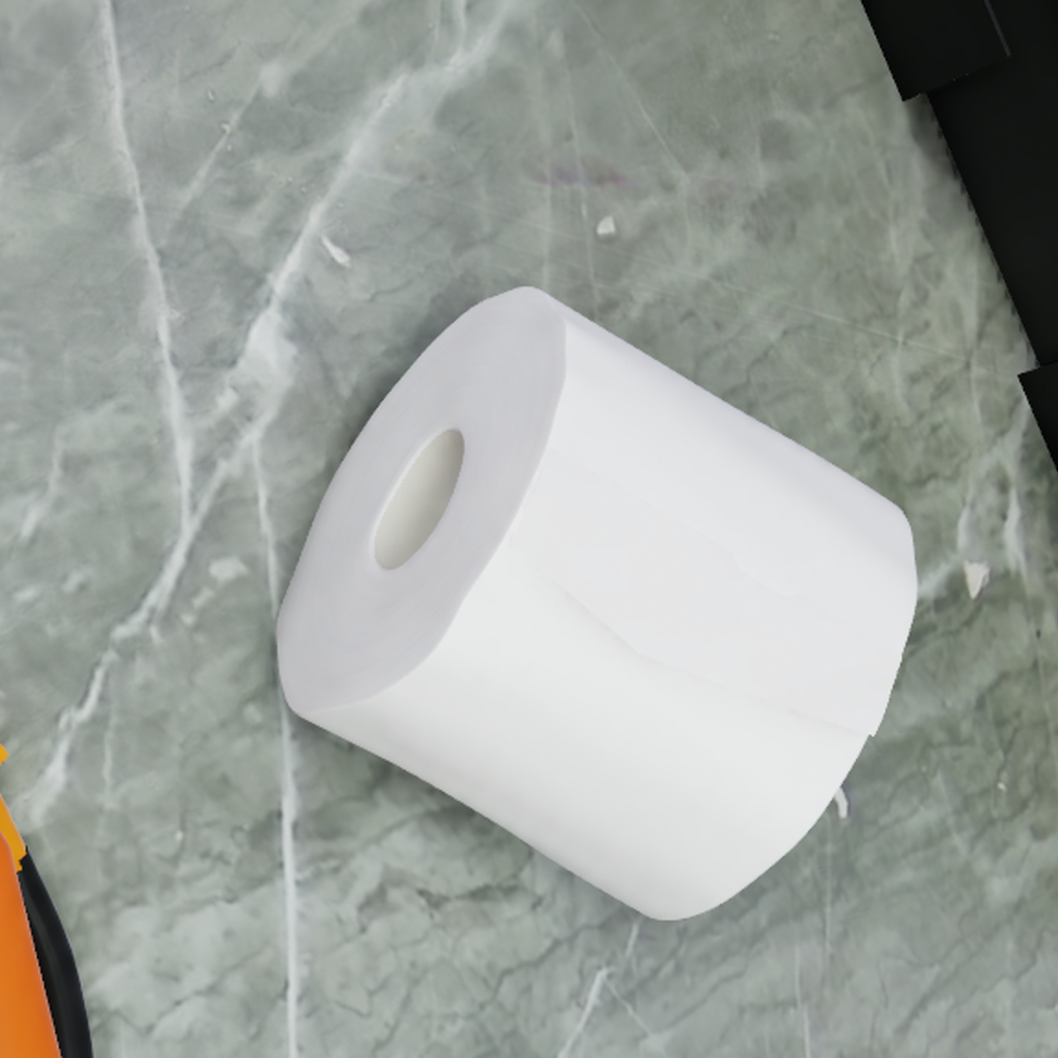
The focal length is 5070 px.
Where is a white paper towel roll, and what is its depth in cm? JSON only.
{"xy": [535, 520], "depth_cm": 108.8}
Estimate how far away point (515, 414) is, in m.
1.114
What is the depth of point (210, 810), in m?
1.153
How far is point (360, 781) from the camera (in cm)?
117.7
